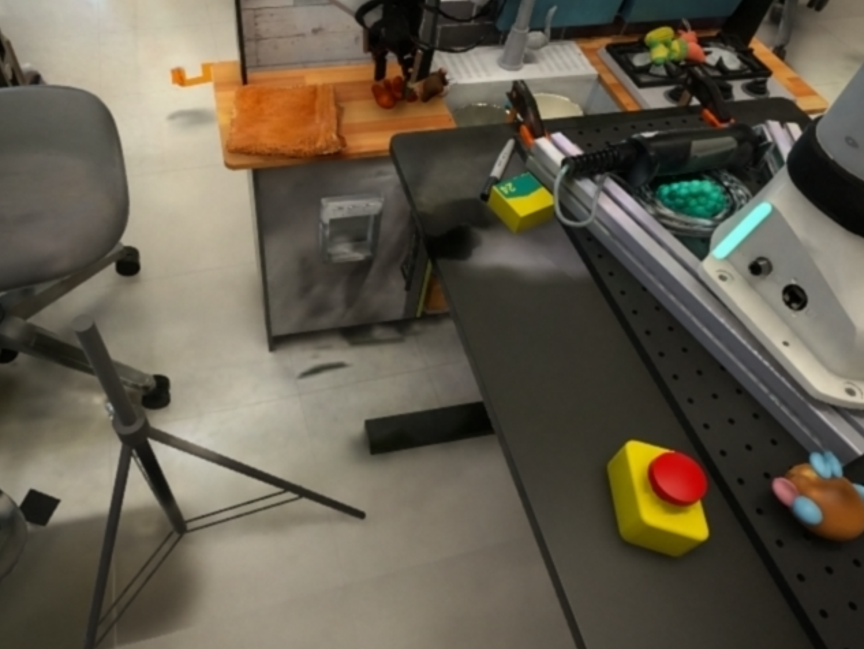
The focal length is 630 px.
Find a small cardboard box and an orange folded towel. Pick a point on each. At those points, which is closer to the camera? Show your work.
Small cardboard box: pixel (534, 208), depth ≈ 70.0 cm
Orange folded towel: pixel (288, 134), depth ≈ 101.2 cm
Depths: 70.0 < 101.2
Answer: small cardboard box
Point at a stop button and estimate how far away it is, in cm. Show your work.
Position in the image: (650, 484)
Edge pixels: (655, 447), (660, 551)
Apparent size = √((660 - 655)² + (551 - 447)²) = 104 px
Physical size ≈ 7.9 cm
Depth = focal length · physical size / apparent size = 630 · 7.9 / 104 = 47.9 cm
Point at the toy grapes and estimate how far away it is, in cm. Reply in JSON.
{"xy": [691, 204], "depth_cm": 69.5}
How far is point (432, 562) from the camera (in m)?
1.170
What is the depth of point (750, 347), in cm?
56.2
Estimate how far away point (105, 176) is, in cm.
104.9
